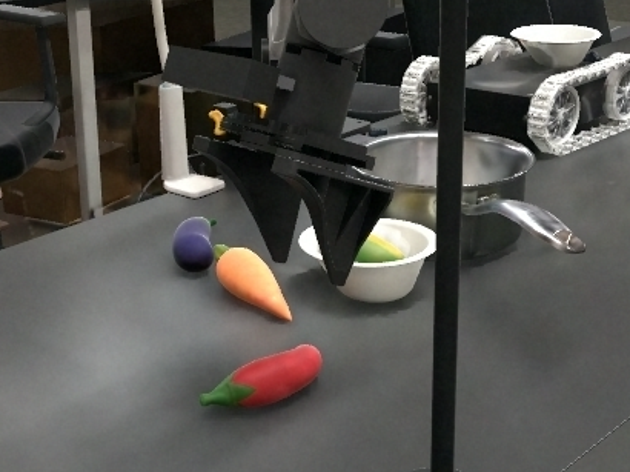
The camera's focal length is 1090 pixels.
1. I need to know: is the point at 435,417 nearer the camera than the orange carrot at pixel 242,263 is?
yes
2. From where the camera stands, is the black tracked vehicle at pixel 553,111 or the red chilli at pixel 297,366 closer?
the red chilli
3. Guess how far the purple eggplant at pixel 195,257 is from the lens.
39.8 inches
4. How long would a straight line from the purple eggplant at pixel 195,257 to the point at 283,320 be?
4.9 inches
